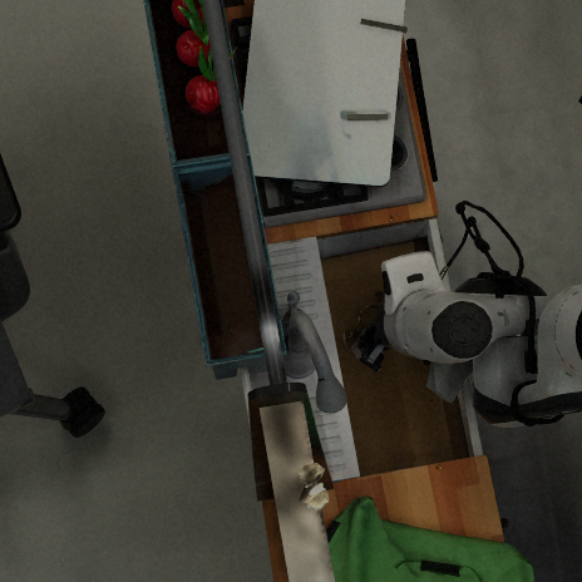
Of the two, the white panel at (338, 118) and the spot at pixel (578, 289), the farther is the white panel at (338, 118).
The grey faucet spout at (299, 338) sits 3.20 m from the camera.
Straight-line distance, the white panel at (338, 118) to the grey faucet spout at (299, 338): 0.34 m.
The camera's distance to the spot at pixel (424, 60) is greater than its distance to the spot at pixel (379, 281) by 0.62 m.
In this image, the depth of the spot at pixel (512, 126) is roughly 4.04 m.
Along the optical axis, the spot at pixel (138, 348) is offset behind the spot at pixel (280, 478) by 1.14 m.
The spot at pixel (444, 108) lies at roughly 4.05 m from the camera.
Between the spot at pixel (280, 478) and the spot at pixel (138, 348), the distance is 1.17 m.
